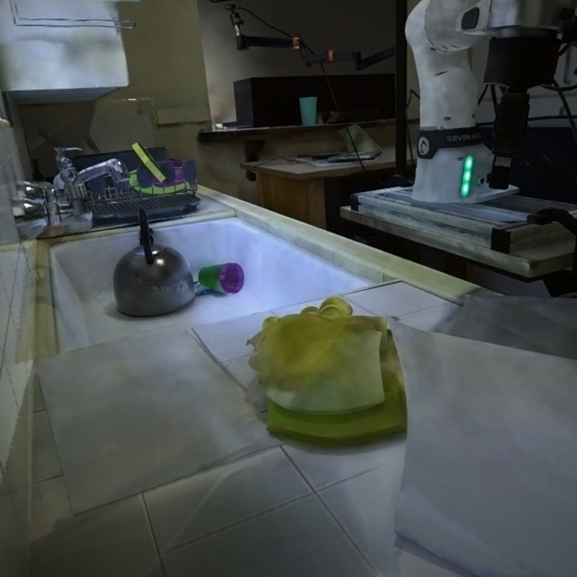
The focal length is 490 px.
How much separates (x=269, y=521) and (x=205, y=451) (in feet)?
0.294

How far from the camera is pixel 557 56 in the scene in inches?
21.29

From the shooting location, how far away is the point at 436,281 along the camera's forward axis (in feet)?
2.366

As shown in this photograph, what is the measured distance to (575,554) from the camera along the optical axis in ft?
0.912

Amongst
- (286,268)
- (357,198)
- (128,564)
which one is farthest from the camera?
(357,198)

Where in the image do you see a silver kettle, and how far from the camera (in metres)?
(133, 282), 1.106 metres

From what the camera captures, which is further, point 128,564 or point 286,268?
point 286,268

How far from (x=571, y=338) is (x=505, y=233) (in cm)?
33.3

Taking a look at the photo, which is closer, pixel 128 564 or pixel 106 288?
pixel 128 564

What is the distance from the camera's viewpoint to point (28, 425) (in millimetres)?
417

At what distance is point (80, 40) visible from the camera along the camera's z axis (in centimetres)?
128.1

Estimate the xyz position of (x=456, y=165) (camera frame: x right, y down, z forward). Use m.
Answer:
(0.328, -0.240, 0.966)

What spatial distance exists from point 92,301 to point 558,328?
41.20 inches

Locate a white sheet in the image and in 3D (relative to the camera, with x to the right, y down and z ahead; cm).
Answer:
(161, 419), at (-11.2, 11.6, 43.6)

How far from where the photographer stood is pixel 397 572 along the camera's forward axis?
28.3 cm

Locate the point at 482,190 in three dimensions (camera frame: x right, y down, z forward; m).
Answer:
(0.395, -0.200, 1.006)

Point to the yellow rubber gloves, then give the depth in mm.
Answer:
[351, 382], 417 mm

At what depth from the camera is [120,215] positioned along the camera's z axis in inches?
50.46

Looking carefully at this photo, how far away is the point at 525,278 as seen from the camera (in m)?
0.852

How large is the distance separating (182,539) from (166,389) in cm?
19.1
